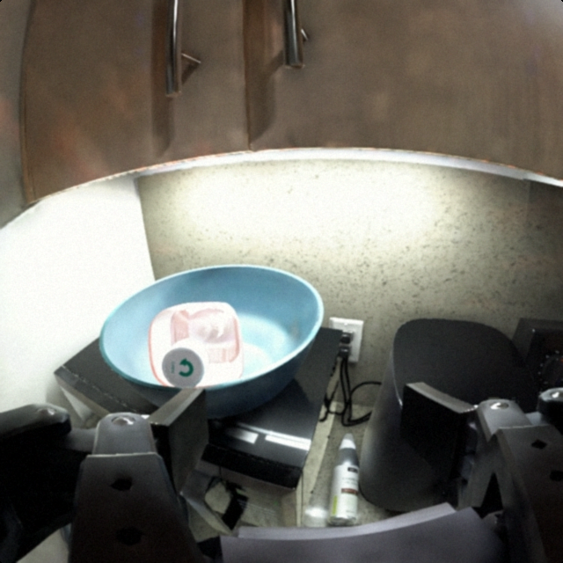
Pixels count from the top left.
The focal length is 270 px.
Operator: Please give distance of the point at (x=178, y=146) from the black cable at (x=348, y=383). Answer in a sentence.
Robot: Between the point at (x=178, y=146) and the black cable at (x=348, y=383), the distance is 551 millimeters.
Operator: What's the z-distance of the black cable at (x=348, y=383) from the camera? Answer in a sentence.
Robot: Seen from the camera, the black cable at (x=348, y=383) lies at a depth of 564 millimeters.
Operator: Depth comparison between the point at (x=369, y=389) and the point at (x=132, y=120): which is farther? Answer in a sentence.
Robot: Comparing the point at (x=369, y=389) with the point at (x=132, y=120), the object at greater depth is the point at (x=369, y=389).
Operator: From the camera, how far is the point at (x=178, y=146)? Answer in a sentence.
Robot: In this image, the depth of the point at (x=178, y=146) is roughly 203 millimeters.
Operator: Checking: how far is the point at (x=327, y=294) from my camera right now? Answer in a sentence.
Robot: The distance between the lens and the point at (x=327, y=294) is 546 millimeters.
